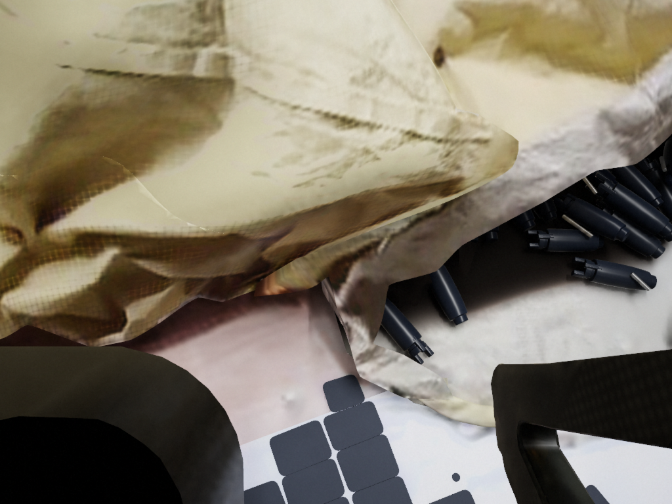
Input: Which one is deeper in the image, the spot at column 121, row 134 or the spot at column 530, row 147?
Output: spot at column 530, row 147
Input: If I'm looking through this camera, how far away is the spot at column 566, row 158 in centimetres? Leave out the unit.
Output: 30
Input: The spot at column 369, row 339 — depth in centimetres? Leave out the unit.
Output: 32
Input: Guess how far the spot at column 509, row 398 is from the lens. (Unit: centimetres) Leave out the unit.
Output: 9
